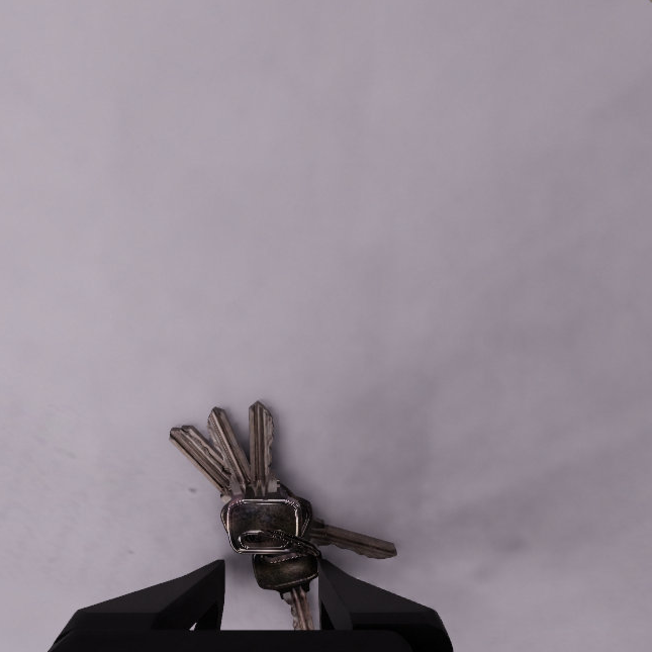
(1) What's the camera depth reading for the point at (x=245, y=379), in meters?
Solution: 0.143 metres
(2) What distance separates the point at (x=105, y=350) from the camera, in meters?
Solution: 0.137 metres
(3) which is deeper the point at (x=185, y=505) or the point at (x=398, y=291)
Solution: the point at (x=185, y=505)
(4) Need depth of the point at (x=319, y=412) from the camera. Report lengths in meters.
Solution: 0.148 metres
